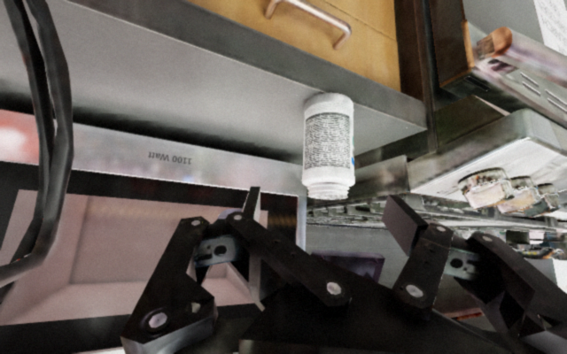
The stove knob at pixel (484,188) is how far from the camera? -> 27.8 centimetres
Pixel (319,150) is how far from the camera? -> 22.4 centimetres
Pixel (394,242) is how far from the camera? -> 109.8 centimetres
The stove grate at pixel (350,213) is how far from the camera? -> 44.1 centimetres
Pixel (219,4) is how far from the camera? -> 23.9 centimetres
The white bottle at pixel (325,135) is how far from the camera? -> 22.5 centimetres
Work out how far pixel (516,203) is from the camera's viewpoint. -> 30.8 centimetres
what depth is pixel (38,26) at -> 7.3 centimetres
